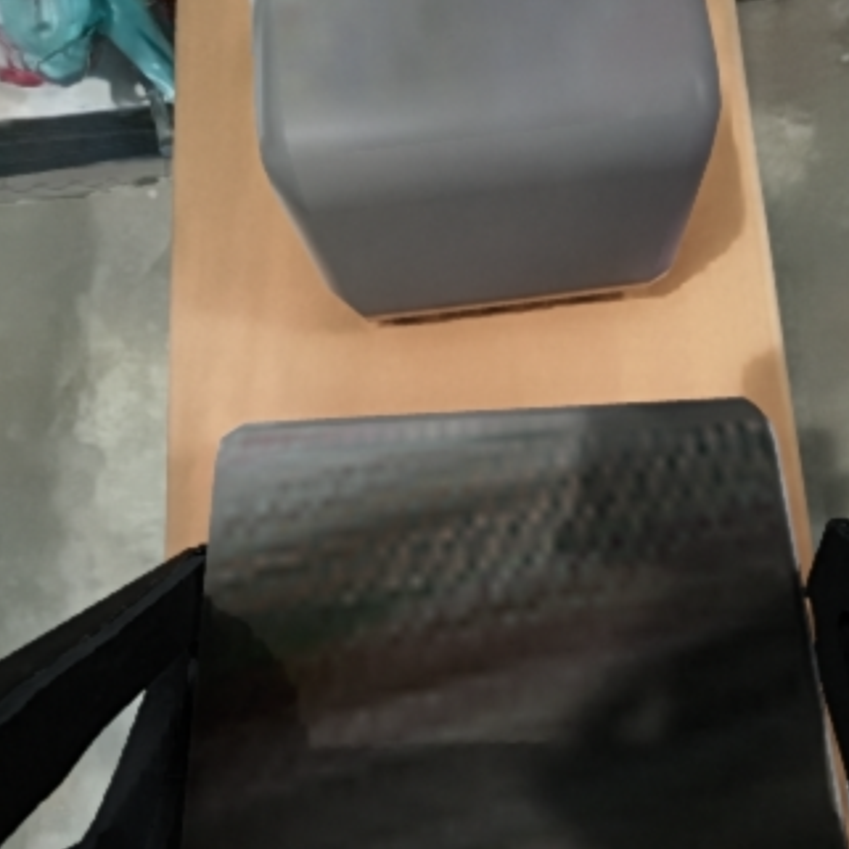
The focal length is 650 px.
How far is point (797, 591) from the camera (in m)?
0.084
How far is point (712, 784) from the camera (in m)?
0.076
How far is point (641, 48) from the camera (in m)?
0.092
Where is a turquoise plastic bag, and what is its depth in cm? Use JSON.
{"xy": [122, 27], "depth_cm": 74.6}
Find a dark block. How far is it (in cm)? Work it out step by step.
Position in the image: (448, 765)
Opposite edges: (196, 689), (817, 663)
Apparent span = √((817 − 196)² + (689 − 663)²) = 622 px
Physical span ≈ 7.7 cm
Distance from the camera = focal length × physical span / apparent span = 650 × 7.7 / 622 = 8.0 cm
